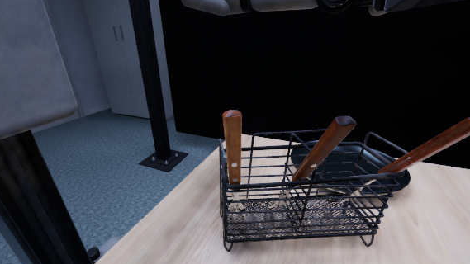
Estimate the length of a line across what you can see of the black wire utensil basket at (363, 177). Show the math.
True size ≈ 20.3 cm
Opposite edges: (219, 192), (398, 185)
Size in pixels = √((398 - 219)² + (192 - 185)²) = 179 px
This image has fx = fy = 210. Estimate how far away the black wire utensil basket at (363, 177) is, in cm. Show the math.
Depth = focal length · true size / size in pixels = 210 · 20.3 / 179 = 23.8 cm
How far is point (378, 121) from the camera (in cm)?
114.3
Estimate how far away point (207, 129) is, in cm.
169.1
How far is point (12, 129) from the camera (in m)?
0.28
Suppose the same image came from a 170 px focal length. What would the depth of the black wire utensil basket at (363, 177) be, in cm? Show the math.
Depth = focal length · true size / size in pixels = 170 · 20.3 / 179 = 19.3 cm
